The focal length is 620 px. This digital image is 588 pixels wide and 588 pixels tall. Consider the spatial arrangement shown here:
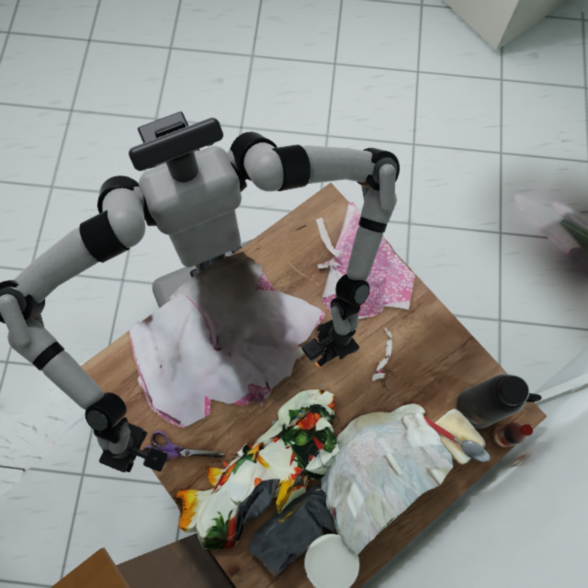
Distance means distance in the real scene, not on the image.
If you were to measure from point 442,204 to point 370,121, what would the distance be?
0.511 m

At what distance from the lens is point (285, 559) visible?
4.894 ft

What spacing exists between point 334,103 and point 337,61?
234 mm

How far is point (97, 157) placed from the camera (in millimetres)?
2774

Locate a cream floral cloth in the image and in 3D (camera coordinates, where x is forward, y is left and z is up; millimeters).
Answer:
[310,429], at (1589, -43, -346)

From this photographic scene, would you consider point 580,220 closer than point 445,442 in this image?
No

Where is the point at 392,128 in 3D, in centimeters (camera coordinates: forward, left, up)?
(283.0, -45.0, 75.5)

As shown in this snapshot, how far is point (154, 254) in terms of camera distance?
8.638 feet

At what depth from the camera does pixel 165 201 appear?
1.270m

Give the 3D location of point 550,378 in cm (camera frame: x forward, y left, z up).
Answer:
(248.0, -102.4, -33.5)

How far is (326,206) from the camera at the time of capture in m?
1.842

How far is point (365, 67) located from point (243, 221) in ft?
3.179

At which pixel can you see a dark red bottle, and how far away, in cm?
(503,434), 154.6 cm

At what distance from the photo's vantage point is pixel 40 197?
2.712m

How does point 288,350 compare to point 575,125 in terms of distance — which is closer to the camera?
point 288,350

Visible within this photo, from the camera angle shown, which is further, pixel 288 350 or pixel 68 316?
pixel 68 316

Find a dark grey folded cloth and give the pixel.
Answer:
(293, 527)

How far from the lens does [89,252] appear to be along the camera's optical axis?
1.193 m

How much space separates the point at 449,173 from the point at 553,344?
2.812ft

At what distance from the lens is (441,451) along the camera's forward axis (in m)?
1.481
